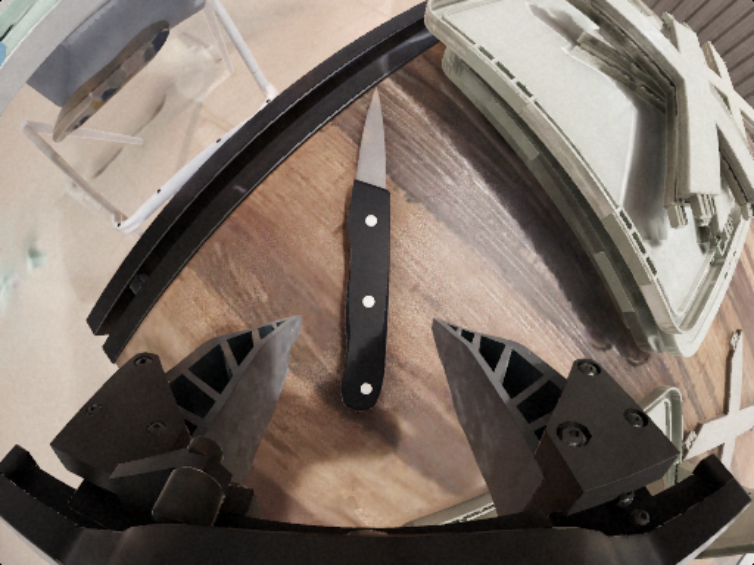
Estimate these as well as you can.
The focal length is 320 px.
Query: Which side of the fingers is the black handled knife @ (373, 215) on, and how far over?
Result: My estimate is 3 mm to the right.
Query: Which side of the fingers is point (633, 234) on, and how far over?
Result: My estimate is 133 mm to the right.
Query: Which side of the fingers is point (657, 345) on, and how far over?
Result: My estimate is 182 mm to the right.
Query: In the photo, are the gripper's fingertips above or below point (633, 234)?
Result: In the photo, the gripper's fingertips are below point (633, 234).
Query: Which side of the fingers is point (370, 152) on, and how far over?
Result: My estimate is 1 mm to the right.
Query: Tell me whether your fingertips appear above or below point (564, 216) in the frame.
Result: In the frame, the fingertips are below point (564, 216).
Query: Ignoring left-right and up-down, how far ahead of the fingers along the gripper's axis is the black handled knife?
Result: Approx. 58 mm.
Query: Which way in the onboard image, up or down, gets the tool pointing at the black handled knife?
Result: That's a move up.
